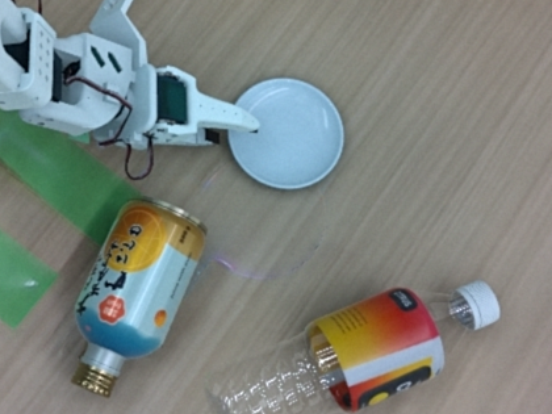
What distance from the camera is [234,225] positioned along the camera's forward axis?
64.0 centimetres

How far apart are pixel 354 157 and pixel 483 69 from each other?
0.451ft

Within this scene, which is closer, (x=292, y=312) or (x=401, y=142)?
(x=292, y=312)

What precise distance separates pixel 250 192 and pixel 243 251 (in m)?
0.05

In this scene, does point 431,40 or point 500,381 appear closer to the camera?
point 500,381

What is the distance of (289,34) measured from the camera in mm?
688

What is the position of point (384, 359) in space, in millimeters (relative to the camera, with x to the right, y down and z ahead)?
(71, 100, 563)

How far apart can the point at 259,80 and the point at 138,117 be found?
144 millimetres

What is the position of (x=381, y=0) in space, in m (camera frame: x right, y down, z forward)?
(0.088, -0.172, 0.708)

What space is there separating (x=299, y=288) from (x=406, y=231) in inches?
3.79

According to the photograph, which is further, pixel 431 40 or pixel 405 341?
pixel 431 40

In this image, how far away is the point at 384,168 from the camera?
66.9cm

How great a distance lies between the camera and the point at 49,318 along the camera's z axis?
1.978 ft

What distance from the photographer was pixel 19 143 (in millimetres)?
632

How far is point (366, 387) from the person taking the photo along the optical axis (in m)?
0.56

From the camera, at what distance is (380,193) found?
0.66 metres

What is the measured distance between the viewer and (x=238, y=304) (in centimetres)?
62.5
